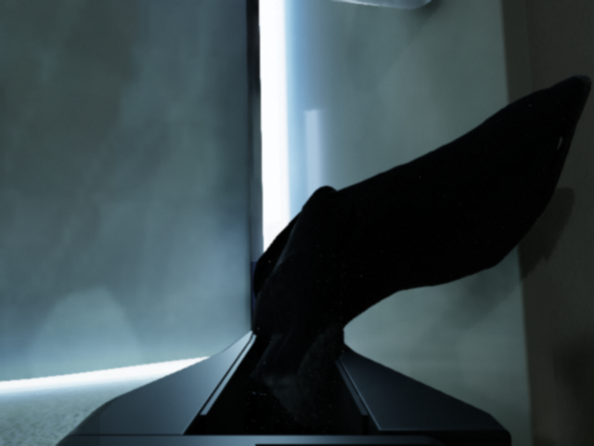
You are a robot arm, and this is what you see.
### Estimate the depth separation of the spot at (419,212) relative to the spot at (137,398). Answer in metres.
0.070 metres.

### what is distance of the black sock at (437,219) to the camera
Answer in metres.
0.168 metres.

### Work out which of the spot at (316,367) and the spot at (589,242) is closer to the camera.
The spot at (316,367).

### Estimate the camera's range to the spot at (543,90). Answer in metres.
0.188 metres.

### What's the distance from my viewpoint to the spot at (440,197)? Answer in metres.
0.165 metres.

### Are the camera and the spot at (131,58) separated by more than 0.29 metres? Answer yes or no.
Yes.

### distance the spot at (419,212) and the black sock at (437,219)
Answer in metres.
0.011 metres.

